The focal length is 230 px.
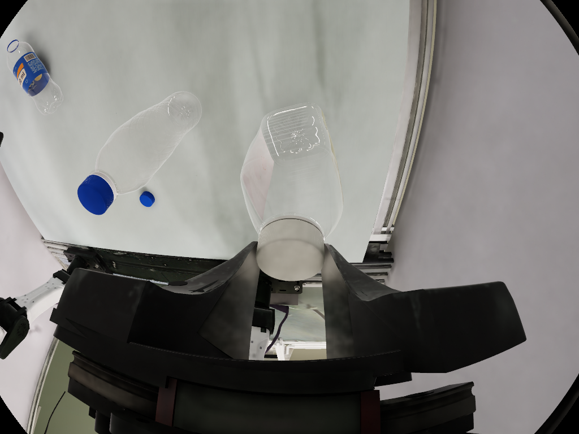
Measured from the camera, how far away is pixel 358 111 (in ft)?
0.941

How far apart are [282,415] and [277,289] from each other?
1.701ft

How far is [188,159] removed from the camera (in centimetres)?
34.5

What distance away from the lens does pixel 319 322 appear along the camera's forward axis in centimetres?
70.6

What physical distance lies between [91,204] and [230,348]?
14.9 centimetres

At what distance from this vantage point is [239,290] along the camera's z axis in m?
0.100

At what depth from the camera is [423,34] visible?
21.7 cm

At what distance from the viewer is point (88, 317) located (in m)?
0.028

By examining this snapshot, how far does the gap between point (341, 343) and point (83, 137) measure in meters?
0.514

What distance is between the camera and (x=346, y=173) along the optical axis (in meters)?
0.352

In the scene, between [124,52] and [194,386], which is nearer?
[194,386]

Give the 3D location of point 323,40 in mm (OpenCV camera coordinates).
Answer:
(42, -216, 228)

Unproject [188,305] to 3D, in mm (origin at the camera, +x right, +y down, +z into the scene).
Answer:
(-24, 21, 50)

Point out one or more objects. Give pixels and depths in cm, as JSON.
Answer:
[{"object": "large clear bottle", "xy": [306, 183], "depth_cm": 14.9}, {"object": "white bottle cap", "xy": [288, 251], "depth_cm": 13.3}, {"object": "clear bottle without label", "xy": [144, 142], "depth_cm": 16.8}]

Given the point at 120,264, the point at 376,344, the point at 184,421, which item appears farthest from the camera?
the point at 120,264

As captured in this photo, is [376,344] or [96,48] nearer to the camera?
[376,344]

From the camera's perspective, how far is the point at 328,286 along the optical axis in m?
0.122

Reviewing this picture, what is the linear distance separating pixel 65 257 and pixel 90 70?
30.48 inches
